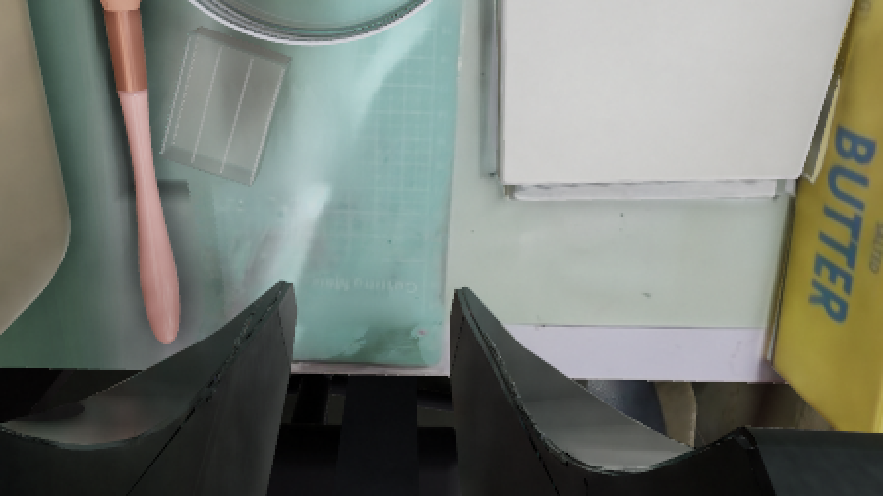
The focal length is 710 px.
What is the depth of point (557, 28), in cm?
25.0
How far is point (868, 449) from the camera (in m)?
0.034
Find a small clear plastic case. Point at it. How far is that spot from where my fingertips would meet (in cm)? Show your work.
Where the fingertips would meet: at (372, 278), depth ~ 14.5 cm
Small clear plastic case: at (238, 91), depth ~ 26.7 cm
Forward = object depth - fingertip depth = 26.7 - 14.5 = 12.2 cm
Right of the fingertips ~ -5.3 cm
Down from the fingertips ~ -5.7 cm
Total distance = sqrt(forward**2 + right**2 + down**2) = sqrt(12.2**2 + (-5.3)**2 + (-5.7)**2) = 14.5 cm
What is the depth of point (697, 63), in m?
0.253
